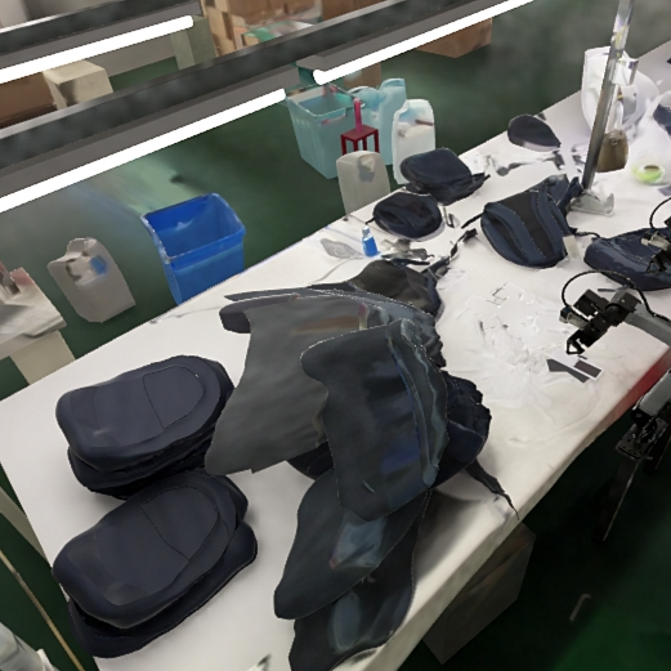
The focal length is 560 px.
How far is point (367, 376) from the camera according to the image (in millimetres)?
1579

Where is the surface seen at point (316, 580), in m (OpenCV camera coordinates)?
(-0.050, 0.638, 1.471)

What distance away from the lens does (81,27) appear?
1.395 m

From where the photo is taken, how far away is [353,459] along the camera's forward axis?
1555 mm

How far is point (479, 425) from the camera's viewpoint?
6.078 feet

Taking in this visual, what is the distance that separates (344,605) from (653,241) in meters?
1.626

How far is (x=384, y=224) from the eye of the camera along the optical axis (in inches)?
115.16

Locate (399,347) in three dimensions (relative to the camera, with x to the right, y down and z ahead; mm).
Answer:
(184, 33, 1597)

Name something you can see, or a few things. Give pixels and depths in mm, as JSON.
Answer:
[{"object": "navy bag", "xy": [528, 215], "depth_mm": 2715}]

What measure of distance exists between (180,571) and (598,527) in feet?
5.449

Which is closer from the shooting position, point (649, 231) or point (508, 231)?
point (649, 231)

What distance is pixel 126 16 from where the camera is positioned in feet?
4.753

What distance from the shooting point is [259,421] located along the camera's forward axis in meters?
1.566

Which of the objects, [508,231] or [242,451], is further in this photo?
[508,231]

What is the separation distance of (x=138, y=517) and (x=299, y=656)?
63.9 centimetres

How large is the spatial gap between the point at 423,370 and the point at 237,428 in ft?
1.796

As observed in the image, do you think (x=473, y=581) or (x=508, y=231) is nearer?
(x=473, y=581)

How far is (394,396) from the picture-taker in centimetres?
157.4
